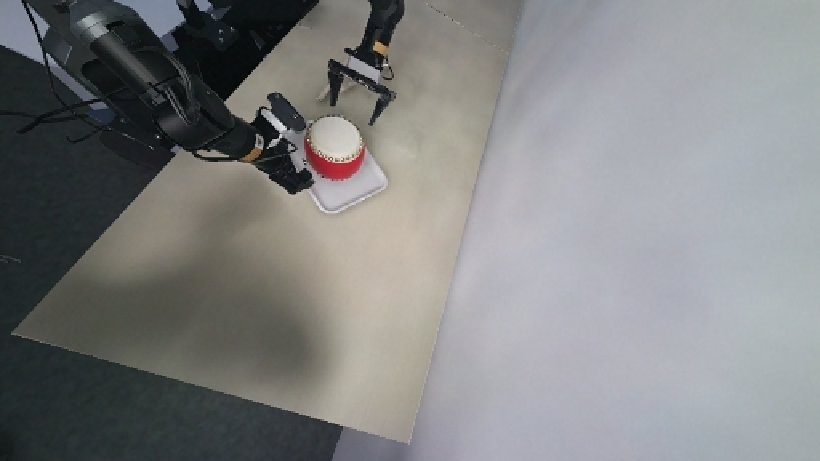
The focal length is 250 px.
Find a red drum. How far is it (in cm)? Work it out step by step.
Location: (333, 136)
Endpoints: (333, 115), (333, 180)
Size in pixels = 180 - 115 = 65 px
Real size ≈ 14.6 cm
Distance from the camera = focal length · real size / size in pixels = 250 · 14.6 / 65 = 56.2 cm
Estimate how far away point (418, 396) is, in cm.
52.7
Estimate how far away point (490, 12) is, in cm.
113.2
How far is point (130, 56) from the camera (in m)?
0.239
